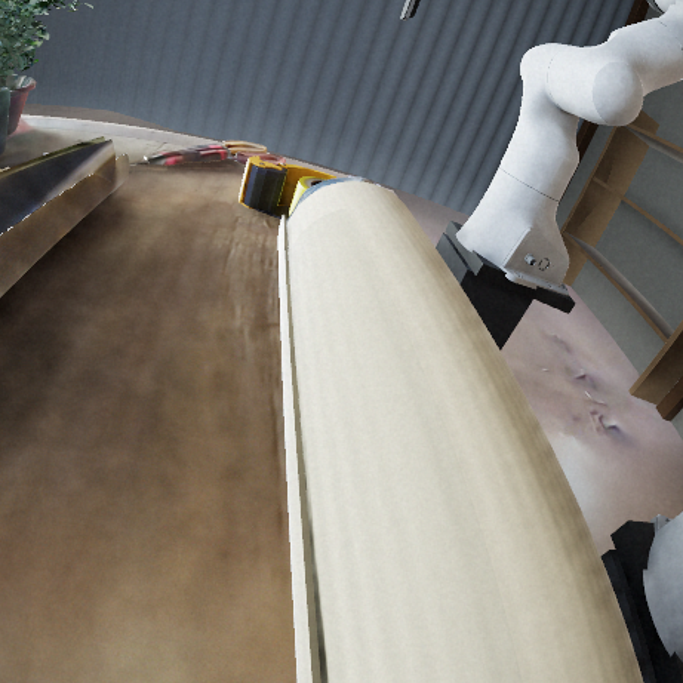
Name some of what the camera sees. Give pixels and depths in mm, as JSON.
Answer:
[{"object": "long beige tube", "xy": [458, 476], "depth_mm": 131}]

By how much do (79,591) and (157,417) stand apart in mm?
125

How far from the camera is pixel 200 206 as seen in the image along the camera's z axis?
55.3 centimetres

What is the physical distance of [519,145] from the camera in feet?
2.106

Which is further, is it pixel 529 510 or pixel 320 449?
pixel 320 449

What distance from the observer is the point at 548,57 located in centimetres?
57.8

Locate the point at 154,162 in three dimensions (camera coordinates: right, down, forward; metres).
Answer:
(-0.268, -0.277, 0.625)

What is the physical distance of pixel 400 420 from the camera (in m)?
0.151

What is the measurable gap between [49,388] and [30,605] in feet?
0.478

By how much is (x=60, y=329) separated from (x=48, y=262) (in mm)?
105

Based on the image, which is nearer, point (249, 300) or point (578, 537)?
point (578, 537)

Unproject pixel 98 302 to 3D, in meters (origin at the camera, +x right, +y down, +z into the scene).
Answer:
(-0.194, -0.036, 0.340)

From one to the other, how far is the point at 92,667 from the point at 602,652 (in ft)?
0.646

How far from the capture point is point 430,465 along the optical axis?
135 mm

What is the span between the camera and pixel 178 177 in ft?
2.034

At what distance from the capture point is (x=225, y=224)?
0.531m

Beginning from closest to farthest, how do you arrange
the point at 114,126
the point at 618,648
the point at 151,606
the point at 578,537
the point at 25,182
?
the point at 618,648 < the point at 578,537 < the point at 151,606 < the point at 25,182 < the point at 114,126

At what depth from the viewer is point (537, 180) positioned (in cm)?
63.9
